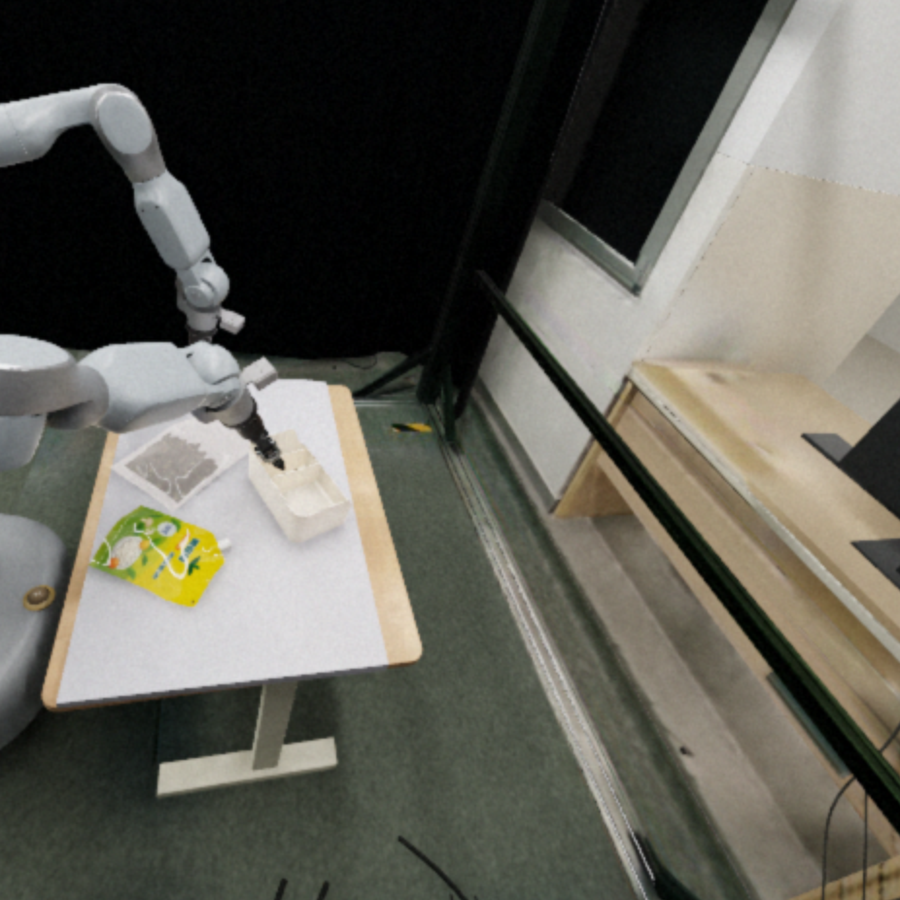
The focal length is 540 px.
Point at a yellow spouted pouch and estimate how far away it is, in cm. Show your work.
Pixel: (152, 547)
Endpoints: (110, 530), (213, 576)
Size in the image = sqrt((213 - 110)**2 + (576 - 530)**2) = 113 px
Actual size ~ 20.2 cm
Distance from the camera = focal length * actual size / size in the image = 540 * 20.2 / 113 = 96.5 cm
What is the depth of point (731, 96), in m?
1.409
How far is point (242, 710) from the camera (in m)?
1.361
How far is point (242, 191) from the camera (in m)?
2.156
